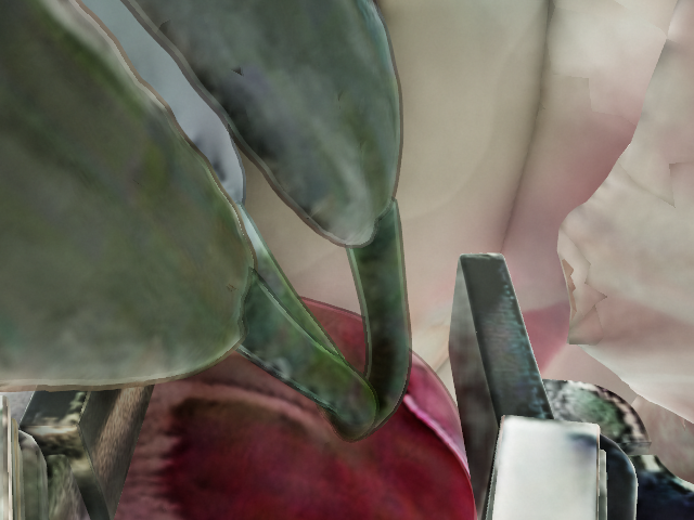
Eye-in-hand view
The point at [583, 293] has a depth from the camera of 8.1 cm.
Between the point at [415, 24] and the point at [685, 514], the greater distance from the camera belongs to the point at [415, 24].
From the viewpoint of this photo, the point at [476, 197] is 18.7 cm away.
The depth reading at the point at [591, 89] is 16.5 cm.
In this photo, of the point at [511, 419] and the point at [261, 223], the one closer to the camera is the point at [511, 419].
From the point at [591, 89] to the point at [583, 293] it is 9.9 cm.
